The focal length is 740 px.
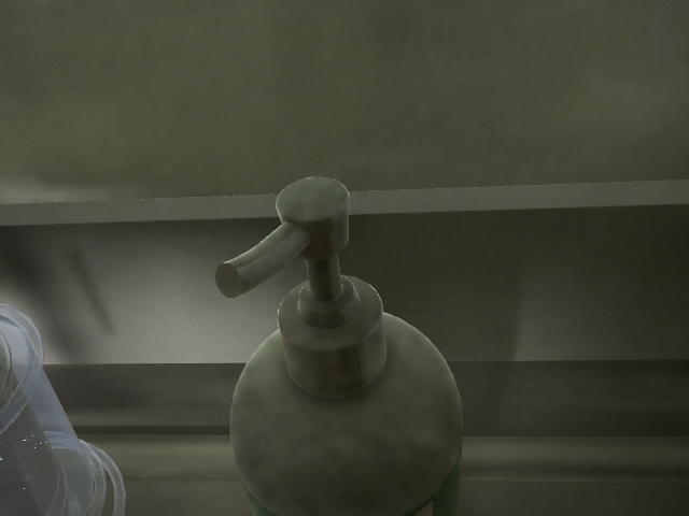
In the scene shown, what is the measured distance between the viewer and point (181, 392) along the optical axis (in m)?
0.395

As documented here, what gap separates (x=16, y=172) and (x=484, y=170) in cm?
21.9

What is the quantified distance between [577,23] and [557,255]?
10.4 centimetres

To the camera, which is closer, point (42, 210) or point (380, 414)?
point (380, 414)

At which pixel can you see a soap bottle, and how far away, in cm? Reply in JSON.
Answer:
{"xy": [391, 448], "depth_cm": 21.8}

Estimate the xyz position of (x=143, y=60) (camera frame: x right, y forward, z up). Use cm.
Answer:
(-8.3, 30.5, 8.2)

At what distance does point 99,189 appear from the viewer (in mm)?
353

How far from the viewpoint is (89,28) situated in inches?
11.68

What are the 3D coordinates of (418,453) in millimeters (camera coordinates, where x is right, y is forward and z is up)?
(22, 222, -59)

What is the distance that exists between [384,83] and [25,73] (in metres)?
0.153

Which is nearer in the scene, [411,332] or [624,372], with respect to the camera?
[411,332]

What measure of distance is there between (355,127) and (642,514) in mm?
208

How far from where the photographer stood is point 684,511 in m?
0.318

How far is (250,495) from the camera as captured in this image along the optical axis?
0.242 m

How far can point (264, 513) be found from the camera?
239mm

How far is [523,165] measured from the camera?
0.325m

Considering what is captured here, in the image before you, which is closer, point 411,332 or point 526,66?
point 411,332

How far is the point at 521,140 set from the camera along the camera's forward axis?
31.7cm
